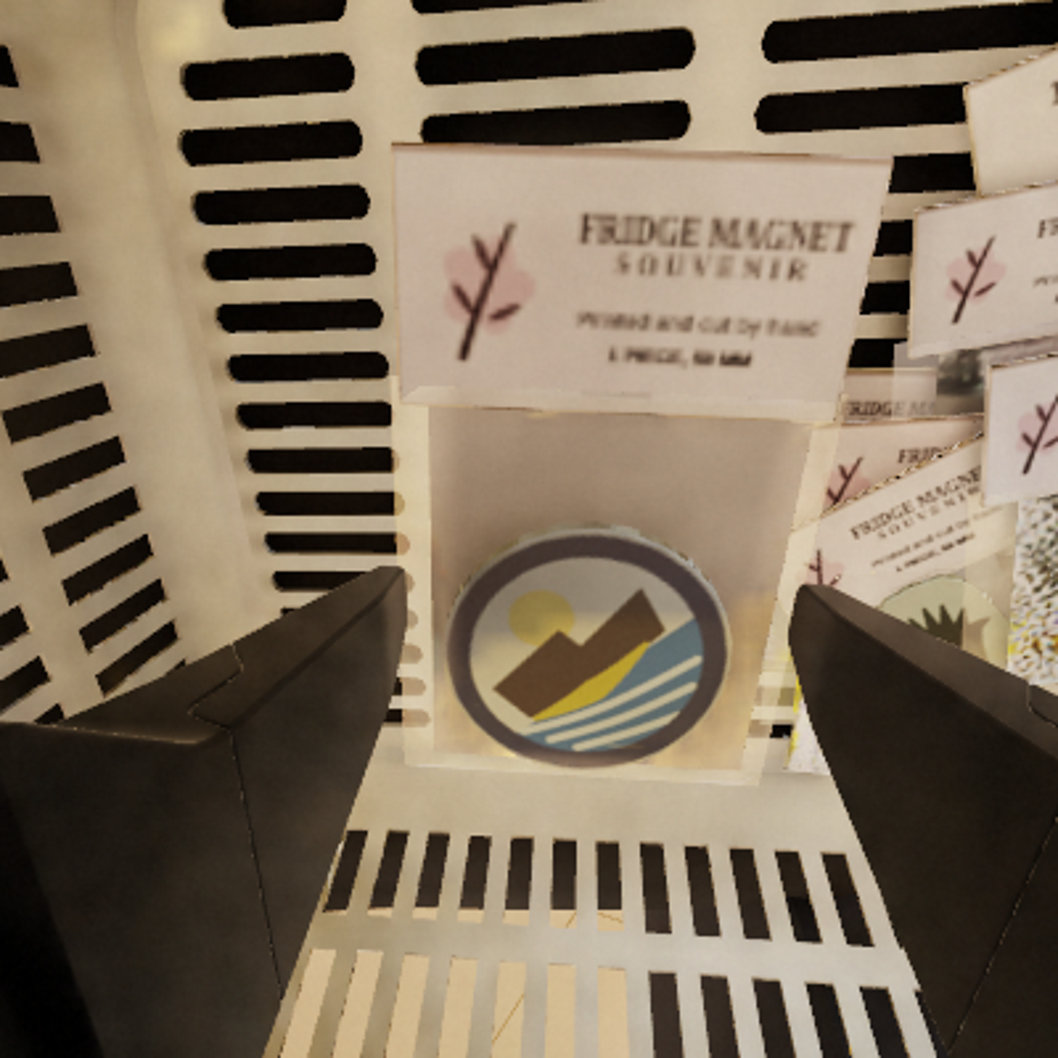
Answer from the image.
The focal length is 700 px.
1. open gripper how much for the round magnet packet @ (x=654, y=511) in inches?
2.4 in.
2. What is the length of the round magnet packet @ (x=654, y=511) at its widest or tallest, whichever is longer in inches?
3.7 in.
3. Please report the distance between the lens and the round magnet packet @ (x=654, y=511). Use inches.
3.9 in.
